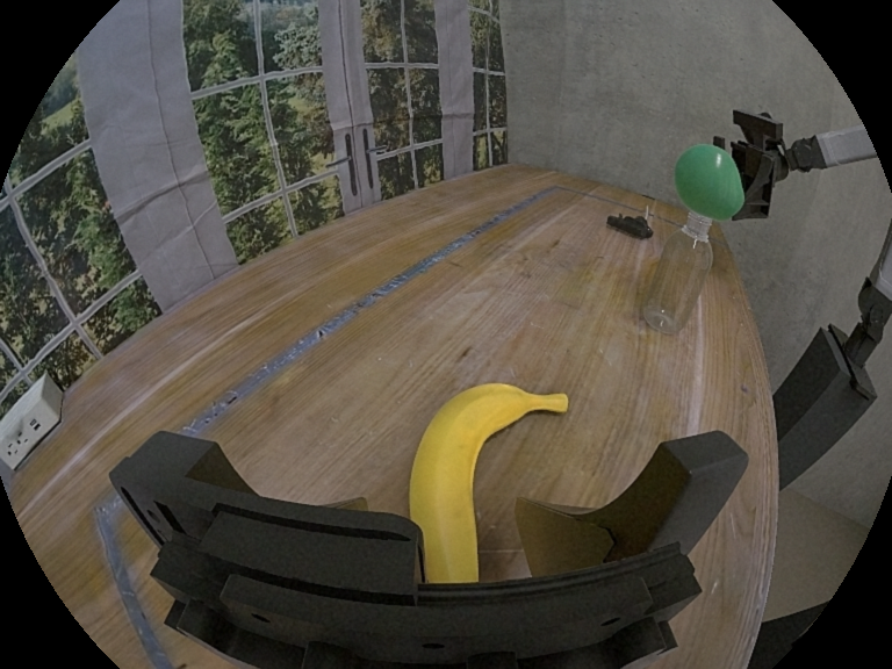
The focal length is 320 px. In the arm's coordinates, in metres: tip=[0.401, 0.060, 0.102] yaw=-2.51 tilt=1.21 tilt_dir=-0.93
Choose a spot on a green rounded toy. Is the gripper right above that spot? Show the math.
Green rounded toy: pixel (702, 187)
Going straight down, the gripper lands at: (441, 512)
Offset right in the image ≈ 0.226 m
Offset up in the image ≈ 0.177 m
Image right, in the arm's axes = (cos(yaw), sin(yaw)) = (cos(-2.51), sin(-2.51)) = (-0.807, -0.590)
Image up, in the arm's axes = (-sin(yaw), cos(yaw)) = (0.590, -0.807)
Move = offset right * image right + offset up * image up = 0.226 * (-0.807, -0.590) + 0.177 * (0.590, -0.807) = (-0.078, -0.276) m
New position = tip + move = (0.401, 0.060) + (-0.078, -0.276) = (0.323, -0.216) m
Distance to move = sqrt((-0.078)^2 + (-0.276)^2) = 0.287 m
Lined up (within 0.02 m)? 0.287 >= 0.02, so no
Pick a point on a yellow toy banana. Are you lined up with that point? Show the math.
Yellow toy banana: pixel (451, 453)
Going straight down, the gripper lands at: (441, 512)
Offset right in the image ≈ 0.006 m
Offset up in the image ≈ 0.037 m
Image right, in the arm's axes = (cos(yaw), sin(yaw)) = (cos(-2.51), sin(-2.51)) = (-0.807, -0.590)
Image up, in the arm's axes = (-sin(yaw), cos(yaw)) = (0.590, -0.807)
Move = offset right * image right + offset up * image up = 0.006 * (-0.807, -0.590) + 0.037 * (0.590, -0.807) = (0.017, -0.033) m
New position = tip + move = (0.401, 0.060) + (0.017, -0.033) = (0.418, 0.027) m
Distance to move = sqrt(0.017^2 + (-0.033)^2) = 0.037 m
Lined up (within 0.02 m)? 0.037 >= 0.02, so no
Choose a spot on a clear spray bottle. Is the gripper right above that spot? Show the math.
Clear spray bottle: pixel (695, 264)
Going straight down, the gripper lands at: (441, 512)
Offset right in the image ≈ 0.248 m
Offset up in the image ≈ 0.176 m
Image right, in the arm's axes = (cos(yaw), sin(yaw)) = (cos(-2.51), sin(-2.51)) = (-0.807, -0.590)
Image up, in the arm's axes = (-sin(yaw), cos(yaw)) = (0.590, -0.807)
Move = offset right * image right + offset up * image up = 0.248 * (-0.807, -0.590) + 0.176 * (0.590, -0.807) = (-0.096, -0.288) m
New position = tip + move = (0.401, 0.060) + (-0.096, -0.288) = (0.305, -0.228) m
Distance to move = sqrt((-0.096)^2 + (-0.288)^2) = 0.304 m
Lined up (within 0.02 m)? 0.304 >= 0.02, so no
